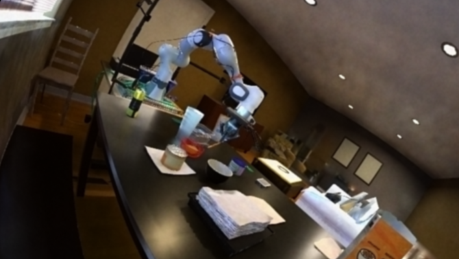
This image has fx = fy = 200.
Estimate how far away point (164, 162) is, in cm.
67.5
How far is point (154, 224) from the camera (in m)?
0.42
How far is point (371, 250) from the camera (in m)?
0.54
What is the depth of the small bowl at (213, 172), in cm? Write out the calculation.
Real span ~ 9.9 cm
Edge pixels: (206, 167), (228, 178)
Apparent span = sqrt((228 - 206)**2 + (178 - 167)**2) = 25 px
Distance from the camera = focal length * real span / apparent span = 200 * 9.9 / 25 = 79.2 cm
